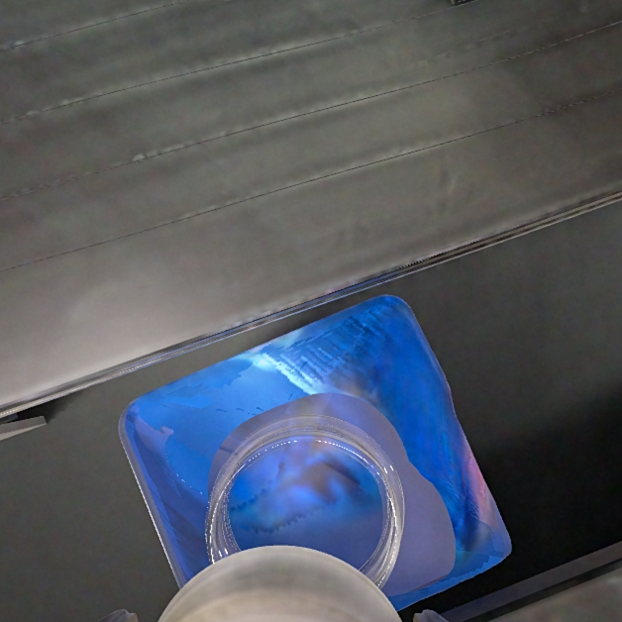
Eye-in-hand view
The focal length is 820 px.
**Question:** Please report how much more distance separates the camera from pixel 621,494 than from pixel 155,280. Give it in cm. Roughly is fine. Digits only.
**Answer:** 15

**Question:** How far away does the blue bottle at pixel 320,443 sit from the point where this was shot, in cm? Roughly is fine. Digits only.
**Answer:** 14

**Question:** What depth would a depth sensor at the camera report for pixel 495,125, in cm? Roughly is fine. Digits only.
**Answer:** 18

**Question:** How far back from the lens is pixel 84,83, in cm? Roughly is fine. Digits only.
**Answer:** 18

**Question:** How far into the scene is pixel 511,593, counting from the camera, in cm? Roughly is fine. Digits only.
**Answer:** 18

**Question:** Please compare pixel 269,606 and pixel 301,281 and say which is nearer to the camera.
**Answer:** pixel 269,606

